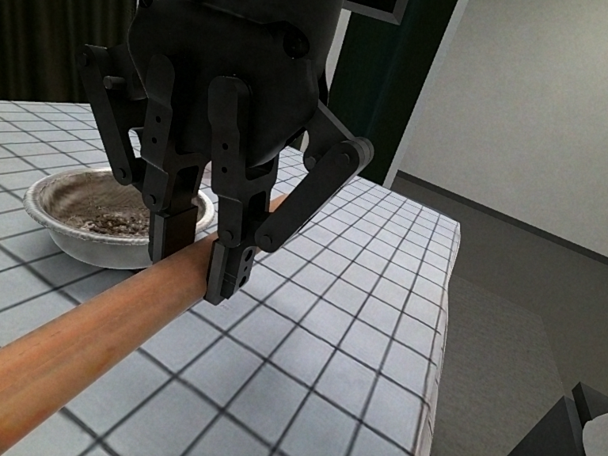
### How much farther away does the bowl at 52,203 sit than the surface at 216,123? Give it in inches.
6.7 in

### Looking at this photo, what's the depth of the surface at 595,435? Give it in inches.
9.4 in

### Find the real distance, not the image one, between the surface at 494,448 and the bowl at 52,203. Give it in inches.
52.3 in

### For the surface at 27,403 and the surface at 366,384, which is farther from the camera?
the surface at 366,384

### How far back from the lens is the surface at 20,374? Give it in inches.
3.9 in

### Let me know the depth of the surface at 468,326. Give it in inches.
62.2 in

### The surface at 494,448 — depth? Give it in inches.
40.2 in

